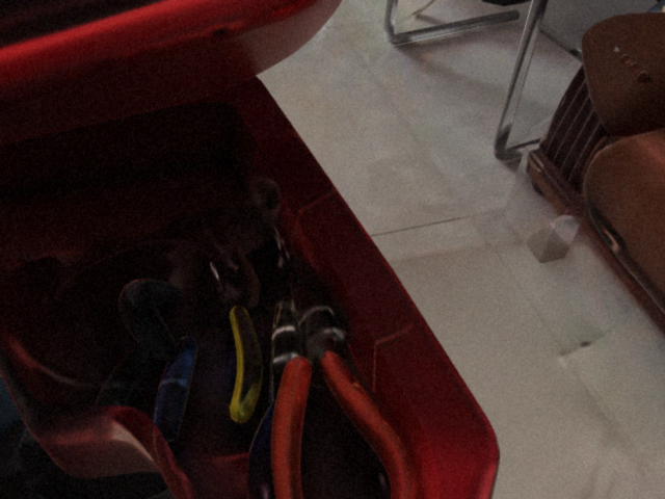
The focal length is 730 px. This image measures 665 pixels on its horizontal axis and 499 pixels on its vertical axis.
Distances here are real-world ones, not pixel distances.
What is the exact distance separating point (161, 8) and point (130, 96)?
0.183ft

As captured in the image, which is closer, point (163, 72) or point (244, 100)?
point (163, 72)

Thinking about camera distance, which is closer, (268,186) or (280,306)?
(280,306)

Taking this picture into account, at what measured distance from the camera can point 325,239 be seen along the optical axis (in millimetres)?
409

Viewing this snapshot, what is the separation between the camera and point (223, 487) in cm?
36.0

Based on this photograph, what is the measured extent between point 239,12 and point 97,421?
21.1cm

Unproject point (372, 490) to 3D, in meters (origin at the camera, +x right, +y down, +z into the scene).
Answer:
(0.020, 0.121, 0.364)

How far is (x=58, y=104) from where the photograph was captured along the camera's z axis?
0.359 meters

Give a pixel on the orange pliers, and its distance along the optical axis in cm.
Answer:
(291, 395), 35.9 cm

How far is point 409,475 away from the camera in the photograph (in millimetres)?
343

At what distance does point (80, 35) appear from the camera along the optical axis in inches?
13.39

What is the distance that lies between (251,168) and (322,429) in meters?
0.189

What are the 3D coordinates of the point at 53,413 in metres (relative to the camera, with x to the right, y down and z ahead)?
(-0.126, 0.074, 0.328)

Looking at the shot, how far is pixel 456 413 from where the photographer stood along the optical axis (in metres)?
0.338

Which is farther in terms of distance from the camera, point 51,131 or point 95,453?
point 51,131

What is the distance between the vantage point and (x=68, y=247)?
46.2 cm

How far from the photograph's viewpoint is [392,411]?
36.0 centimetres

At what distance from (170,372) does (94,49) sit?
163 millimetres
